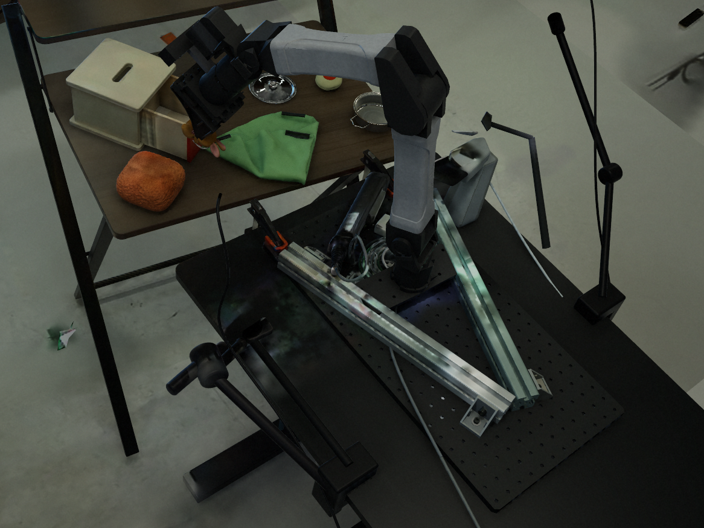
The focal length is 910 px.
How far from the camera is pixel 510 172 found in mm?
2875

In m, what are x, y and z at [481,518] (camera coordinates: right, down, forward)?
(0.193, 0.378, 1.360)

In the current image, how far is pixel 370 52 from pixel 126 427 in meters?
1.181

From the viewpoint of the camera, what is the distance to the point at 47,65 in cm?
289.5

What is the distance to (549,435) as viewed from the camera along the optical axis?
1.451 meters

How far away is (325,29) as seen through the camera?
2064mm

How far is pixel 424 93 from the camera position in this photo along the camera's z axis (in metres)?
1.265

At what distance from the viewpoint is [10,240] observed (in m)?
2.447

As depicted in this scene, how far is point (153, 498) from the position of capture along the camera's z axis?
80.84 inches

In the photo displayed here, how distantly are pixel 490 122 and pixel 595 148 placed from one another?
7.48 inches

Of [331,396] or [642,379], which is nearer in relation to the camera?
[331,396]

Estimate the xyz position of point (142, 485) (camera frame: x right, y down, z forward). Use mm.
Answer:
(-473, 500, 2069)

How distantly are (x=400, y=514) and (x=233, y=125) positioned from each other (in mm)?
853

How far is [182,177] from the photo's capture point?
1.645 metres

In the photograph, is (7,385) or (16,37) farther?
(7,385)

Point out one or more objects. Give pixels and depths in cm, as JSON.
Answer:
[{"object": "black cylinder", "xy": [374, 187], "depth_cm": 166.7}, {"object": "green cloth", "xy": [273, 155], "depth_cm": 174.7}]

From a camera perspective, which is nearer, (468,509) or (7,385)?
(468,509)

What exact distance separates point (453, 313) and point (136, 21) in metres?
0.837
